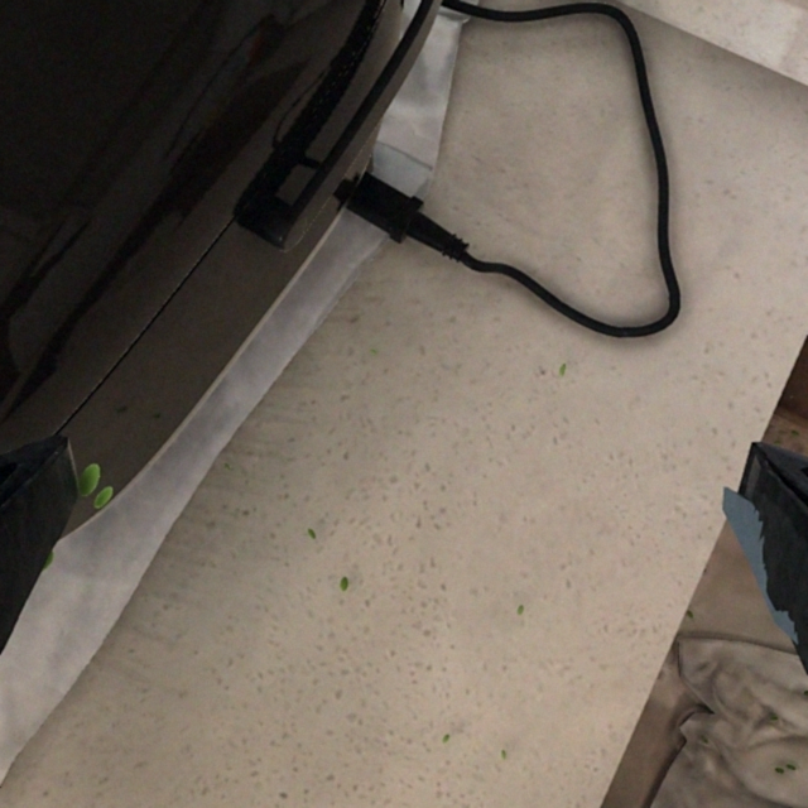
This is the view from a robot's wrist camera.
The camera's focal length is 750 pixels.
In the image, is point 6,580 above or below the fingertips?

In the image, point 6,580 is below the fingertips.

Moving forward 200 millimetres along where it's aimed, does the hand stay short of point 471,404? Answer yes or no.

Yes

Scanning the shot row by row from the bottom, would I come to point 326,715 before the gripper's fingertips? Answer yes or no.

Yes.

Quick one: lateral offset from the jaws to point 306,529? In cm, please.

Should be 5.1 centimetres left.

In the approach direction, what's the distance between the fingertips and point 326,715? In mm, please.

Still 158 millimetres.

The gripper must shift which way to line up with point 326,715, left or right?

Left.

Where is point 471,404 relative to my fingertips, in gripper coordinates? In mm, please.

It's 34 millimetres right, 137 millimetres down and 260 millimetres forward in the gripper's frame.

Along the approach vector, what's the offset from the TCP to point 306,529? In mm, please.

Around 217 millimetres to go.

